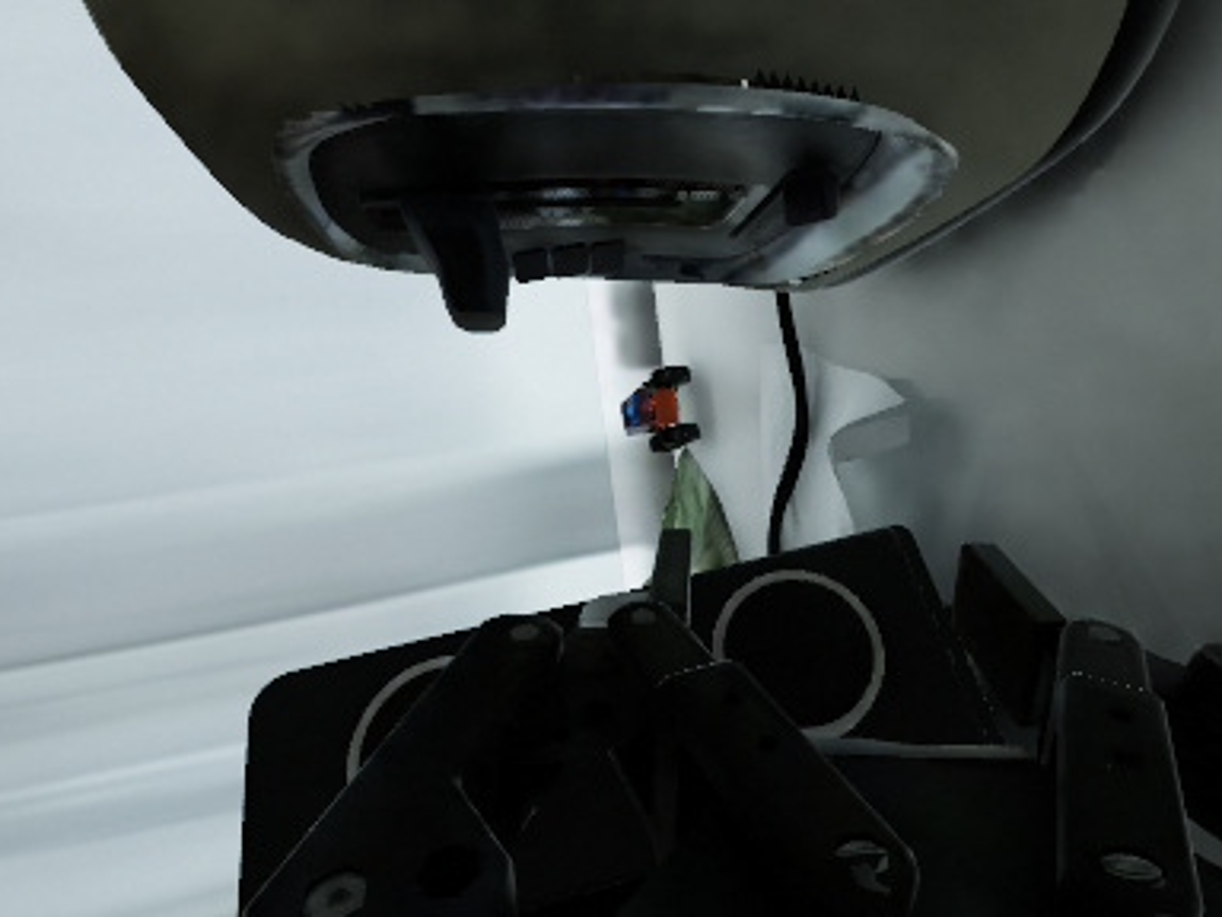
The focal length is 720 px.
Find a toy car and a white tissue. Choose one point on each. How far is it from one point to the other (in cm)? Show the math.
Toy car: pixel (657, 405), depth ~ 47.3 cm
White tissue: pixel (835, 409), depth ~ 28.6 cm
Gap in the image plane ~ 8.3 cm
Depth gap = 47.3 - 28.6 = 18.7 cm
Straight-line distance = sqrt(gap in the image plane**2 + depth gap**2) = sqrt(8.3**2 + 18.7**2) = 20.5 cm
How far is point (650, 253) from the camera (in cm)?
23.1
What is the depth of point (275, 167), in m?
0.133
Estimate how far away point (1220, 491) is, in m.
0.141
